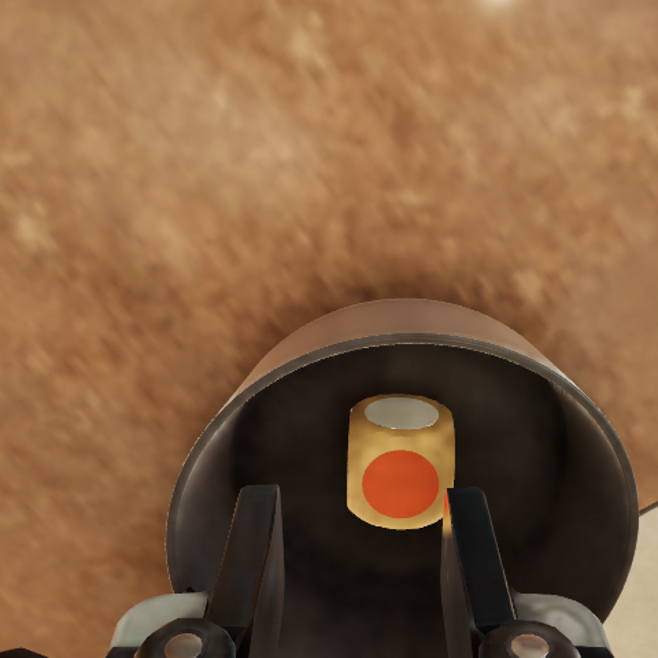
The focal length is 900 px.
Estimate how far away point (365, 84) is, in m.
0.173
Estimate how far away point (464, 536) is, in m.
0.135
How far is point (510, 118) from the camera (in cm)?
17.5
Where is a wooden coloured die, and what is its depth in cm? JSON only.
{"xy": [392, 455], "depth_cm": 17.2}
